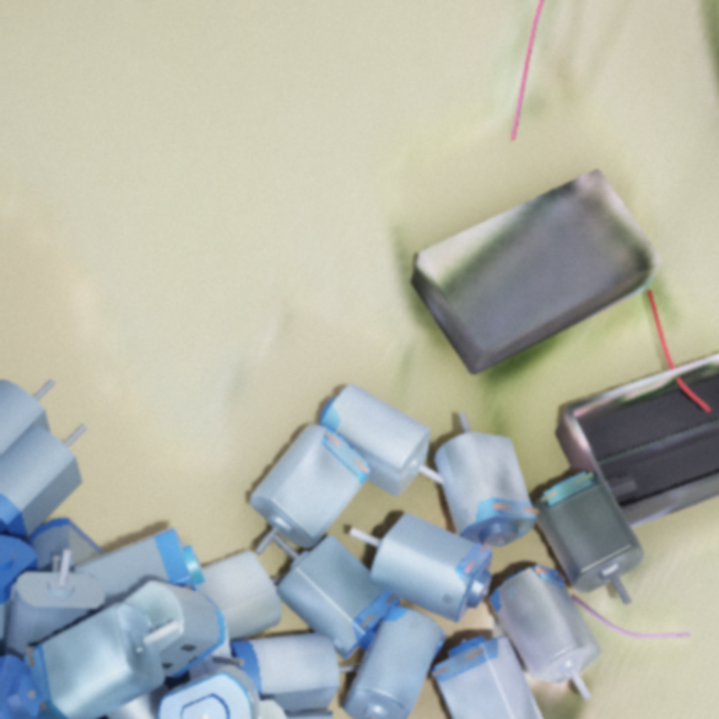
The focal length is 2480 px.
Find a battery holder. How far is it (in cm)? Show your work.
Position in the image: (512, 304)
Edge pixels: (433, 320), (634, 219)
Apparent size = √((634 − 433)² + (320 − 219)²) = 225 px
Physical size ≈ 6.0 cm
Distance from the camera = focal length × physical size ÷ apparent size = 2480 × 6.0 ÷ 225 = 66.1 cm
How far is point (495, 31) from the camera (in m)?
0.70
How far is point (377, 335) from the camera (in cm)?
65.1
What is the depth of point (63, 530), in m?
0.59
